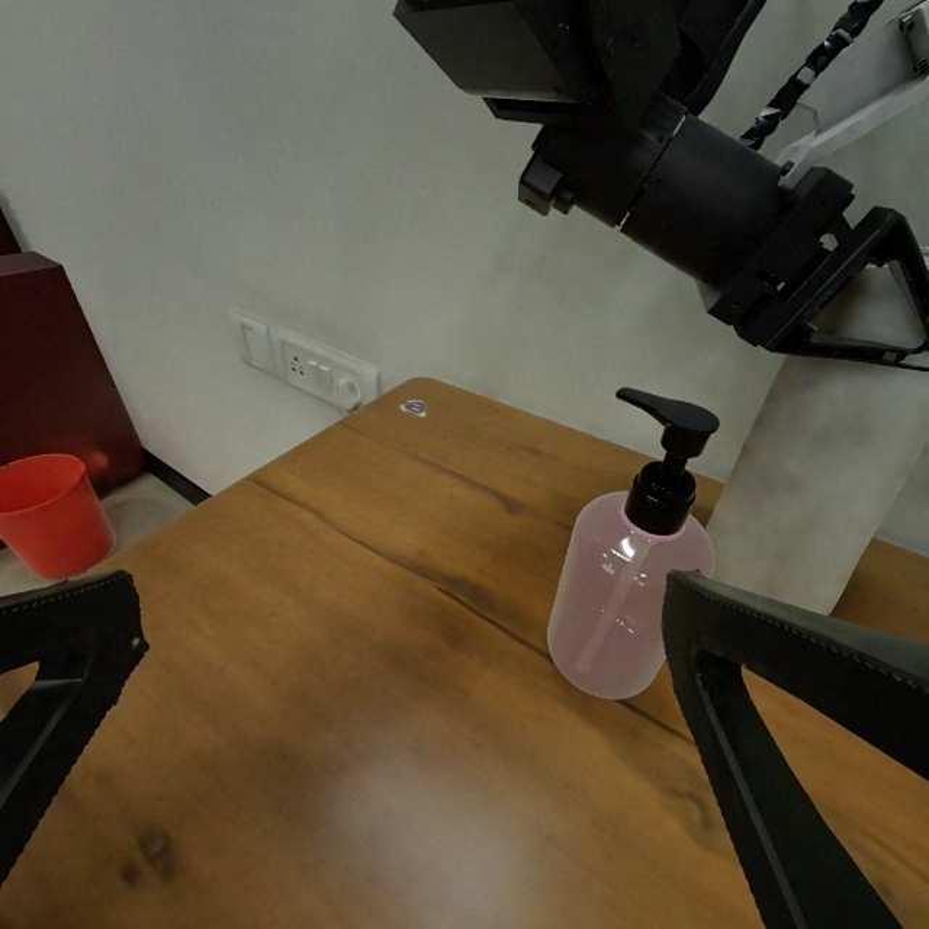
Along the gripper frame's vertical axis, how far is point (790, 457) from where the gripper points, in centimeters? down 3.1cm
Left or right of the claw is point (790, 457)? right
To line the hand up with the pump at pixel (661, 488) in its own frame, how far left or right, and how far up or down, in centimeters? right 9.1cm, down 2.2cm
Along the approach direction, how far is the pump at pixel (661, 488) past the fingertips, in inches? 4.3in
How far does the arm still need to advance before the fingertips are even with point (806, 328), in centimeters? 14.2cm
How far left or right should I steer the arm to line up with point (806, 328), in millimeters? right 159mm
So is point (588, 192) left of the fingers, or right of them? right
